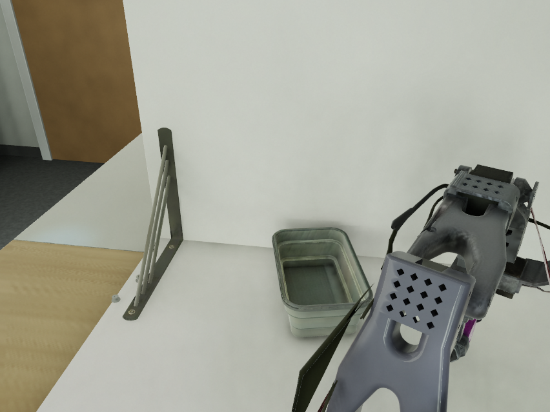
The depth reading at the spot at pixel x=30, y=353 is 21 inches.
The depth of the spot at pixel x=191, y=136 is 25 inches.
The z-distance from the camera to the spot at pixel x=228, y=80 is 23 inches.
